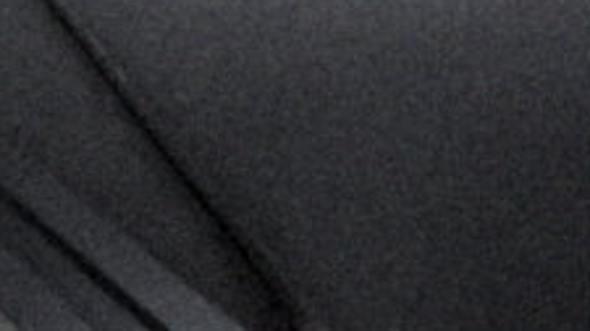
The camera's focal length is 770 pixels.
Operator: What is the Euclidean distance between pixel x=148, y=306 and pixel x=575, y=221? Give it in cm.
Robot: 11.5 cm
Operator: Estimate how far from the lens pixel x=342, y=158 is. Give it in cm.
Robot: 22.0 cm
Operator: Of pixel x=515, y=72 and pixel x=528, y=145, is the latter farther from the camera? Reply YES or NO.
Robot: NO
